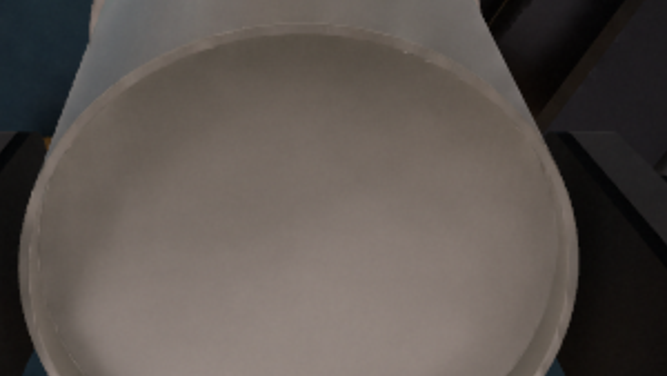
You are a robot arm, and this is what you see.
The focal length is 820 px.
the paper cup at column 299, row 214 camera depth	7.9 cm
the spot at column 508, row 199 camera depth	7.9 cm
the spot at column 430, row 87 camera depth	7.4 cm
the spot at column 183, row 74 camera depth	7.2 cm
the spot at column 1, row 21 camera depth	38.5 cm
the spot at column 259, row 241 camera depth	8.0 cm
